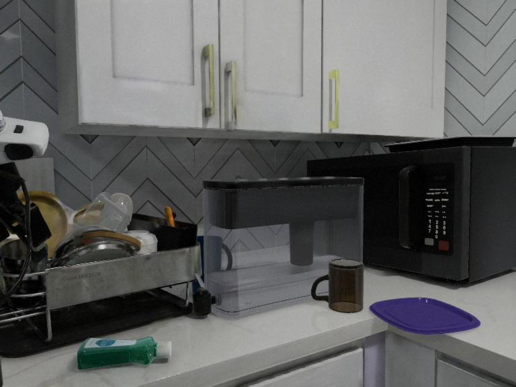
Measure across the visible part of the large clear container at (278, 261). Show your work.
Actual size ≈ 24.0 cm
Edges: (277, 188), (279, 308)
Apparent size = √((279 − 277)² + (308 − 188)²) = 120 px
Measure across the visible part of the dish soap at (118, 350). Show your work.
Actual size ≈ 10.8 cm
Edges: (77, 354), (156, 348)
Apparent size = √((156 − 77)² + (354 − 348)²) = 79 px
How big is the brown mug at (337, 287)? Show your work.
Actual size ≈ 10.7 cm
Edges: (337, 258), (337, 311)
Apparent size = 311 − 258 = 53 px
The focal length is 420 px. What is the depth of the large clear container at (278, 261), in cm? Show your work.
Distance from the camera = focal length × actual size ÷ apparent size = 420 × 24.0 ÷ 120 = 84.0 cm
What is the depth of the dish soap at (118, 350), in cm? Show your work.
Distance from the camera = focal length × actual size ÷ apparent size = 420 × 10.8 ÷ 79 = 57.4 cm
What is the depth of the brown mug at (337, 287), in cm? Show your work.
Distance from the camera = focal length × actual size ÷ apparent size = 420 × 10.7 ÷ 53 = 84.8 cm
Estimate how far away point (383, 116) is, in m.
1.235
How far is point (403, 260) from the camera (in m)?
1.085
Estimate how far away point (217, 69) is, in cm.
93.8
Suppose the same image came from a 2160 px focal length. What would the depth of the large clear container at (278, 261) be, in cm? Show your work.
Distance from the camera = focal length × actual size ÷ apparent size = 2160 × 24.0 ÷ 120 = 432.0 cm
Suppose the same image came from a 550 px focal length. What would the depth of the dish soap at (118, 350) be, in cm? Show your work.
Distance from the camera = focal length × actual size ÷ apparent size = 550 × 10.8 ÷ 79 = 75.2 cm
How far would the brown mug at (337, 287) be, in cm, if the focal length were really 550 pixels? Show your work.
Distance from the camera = focal length × actual size ÷ apparent size = 550 × 10.7 ÷ 53 = 111.0 cm
